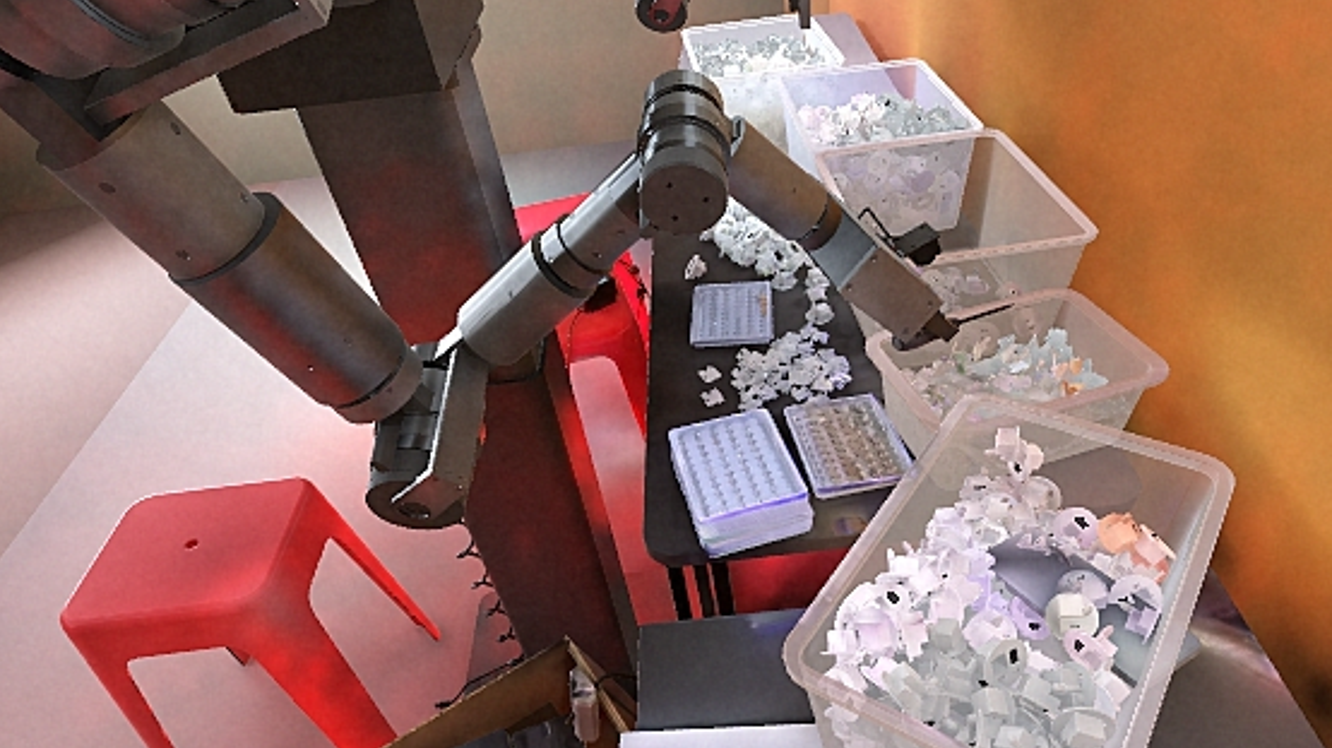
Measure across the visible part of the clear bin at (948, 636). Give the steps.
Physical size ≈ 19.9 cm
Edge pixels: (839, 567), (1170, 680)
Apparent size = √((1170 − 839)² + (680 − 567)²) = 350 px
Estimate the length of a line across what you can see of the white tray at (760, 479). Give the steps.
Physical size ≈ 9.8 cm
Edge pixels: (683, 478), (788, 450)
Apparent size = √((788 − 683)² + (478 − 450)²) = 109 px
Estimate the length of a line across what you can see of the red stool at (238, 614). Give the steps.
Physical size ≈ 46.6 cm
Edge pixels: (153, 495), (329, 740)
Apparent size = √((329 − 153)² + (740 − 495)²) = 302 px
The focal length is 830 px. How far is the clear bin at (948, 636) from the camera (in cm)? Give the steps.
Distance from the camera = focal length × physical size / apparent size = 830 × 19.9 / 350 = 47.2 cm
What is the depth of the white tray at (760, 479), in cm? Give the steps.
Distance from the camera = focal length × physical size / apparent size = 830 × 9.8 / 109 = 74.6 cm
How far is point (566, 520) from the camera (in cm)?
110.2
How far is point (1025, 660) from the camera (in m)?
0.502
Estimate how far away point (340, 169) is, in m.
0.777
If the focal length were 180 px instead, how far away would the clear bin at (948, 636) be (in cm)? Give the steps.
Distance from the camera = focal length × physical size / apparent size = 180 × 19.9 / 350 = 10.2 cm
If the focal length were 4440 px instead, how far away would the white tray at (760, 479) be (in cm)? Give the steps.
Distance from the camera = focal length × physical size / apparent size = 4440 × 9.8 / 109 = 399.2 cm
